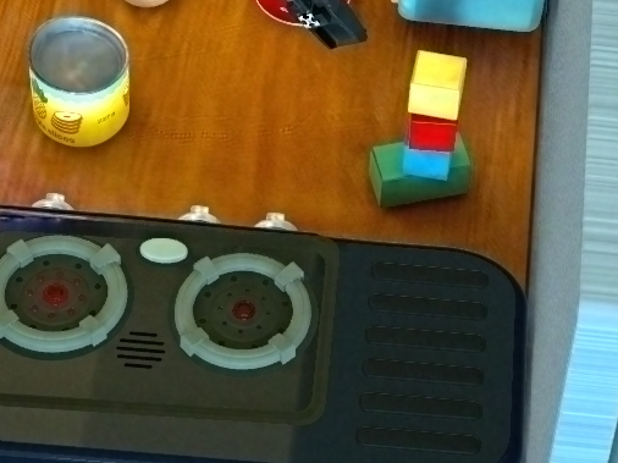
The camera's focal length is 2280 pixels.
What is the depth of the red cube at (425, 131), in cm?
143.7
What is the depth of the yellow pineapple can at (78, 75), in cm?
148.5
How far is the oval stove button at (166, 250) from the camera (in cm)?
140.7
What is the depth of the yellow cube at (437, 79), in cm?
138.9
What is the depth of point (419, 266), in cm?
140.3
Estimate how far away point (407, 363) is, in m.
1.36
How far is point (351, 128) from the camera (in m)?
1.52
